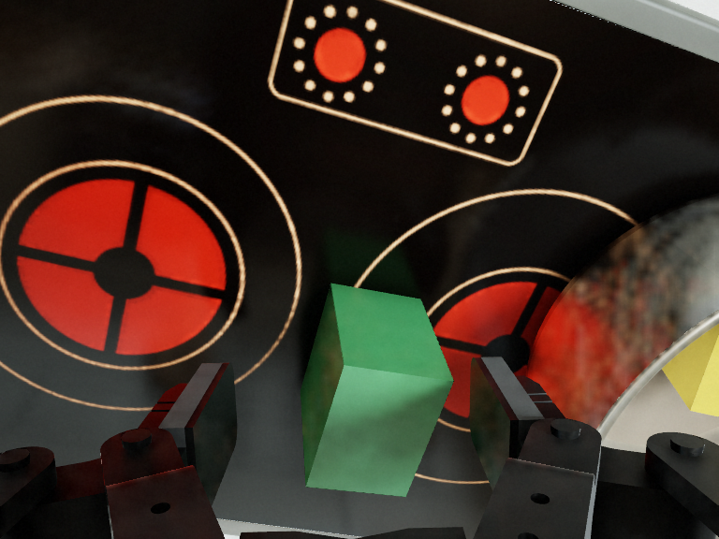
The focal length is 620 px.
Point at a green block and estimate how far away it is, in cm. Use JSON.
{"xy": [346, 405], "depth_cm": 14.2}
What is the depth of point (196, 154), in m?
0.15
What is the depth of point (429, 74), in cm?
14.6
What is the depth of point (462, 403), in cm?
19.6
